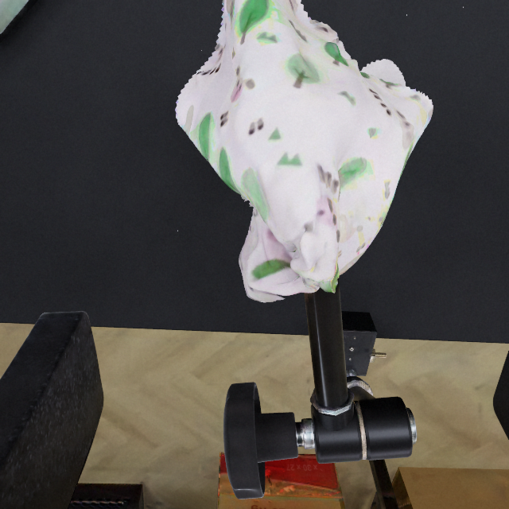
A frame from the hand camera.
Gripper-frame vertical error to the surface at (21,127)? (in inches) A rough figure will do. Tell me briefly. Move the gripper 2 inches down.
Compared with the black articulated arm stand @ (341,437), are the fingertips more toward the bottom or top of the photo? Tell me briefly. The fingertips are closer to the top edge than the black articulated arm stand @ (341,437).
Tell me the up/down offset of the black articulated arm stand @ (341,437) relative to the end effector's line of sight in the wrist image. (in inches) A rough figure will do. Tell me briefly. Shift 7 inches down to line up.
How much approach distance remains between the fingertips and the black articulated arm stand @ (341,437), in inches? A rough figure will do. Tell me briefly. 5 inches or so.
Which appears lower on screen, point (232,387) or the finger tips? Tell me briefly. Point (232,387) is lower in the 2D image.
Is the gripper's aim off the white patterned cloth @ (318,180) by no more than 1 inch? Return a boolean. true
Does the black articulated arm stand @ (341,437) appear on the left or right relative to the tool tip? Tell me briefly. Right, I think.
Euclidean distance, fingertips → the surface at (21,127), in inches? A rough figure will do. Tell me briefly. Around 17 inches to the surface at (21,127).
